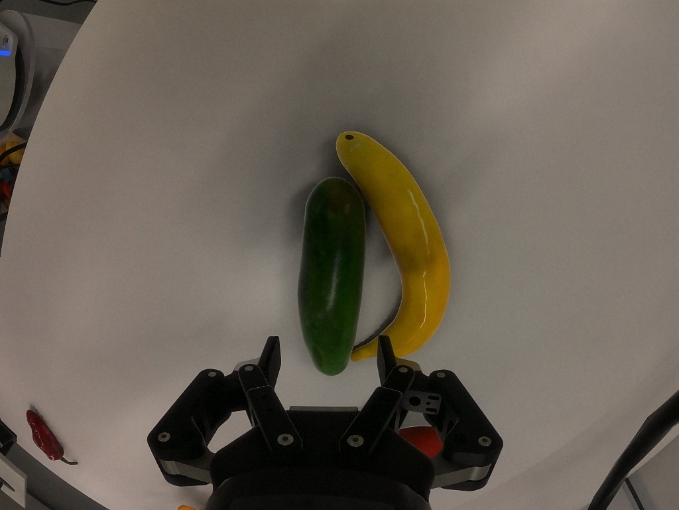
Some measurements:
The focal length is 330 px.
Input: Depth of the green cucumber at (345, 222) from the viewer (cm)?
Output: 21 cm
Input: Which is closer: the point at (170, 81), the red chili pepper at (52, 451)?
Output: the point at (170, 81)
Input: What distance separates the yellow banana at (403, 200) from the camera (cm)?
Output: 20 cm
Input: in the picture how much farther away the point at (643, 313) is than the point at (194, 32)
(in cm)
Output: 10 cm
Input: Range to the point at (461, 199) (cm)?
Output: 24 cm
Input: How distant is the green cucumber at (345, 222) from the red chili pepper at (52, 451) (cm)?
Output: 72 cm
Input: What is the true 3D distance from the yellow banana at (403, 200) to the point at (461, 199) (cm)?
Output: 6 cm
Input: Is the point at (634, 272) more remote from the camera than the point at (654, 451)?
Output: no
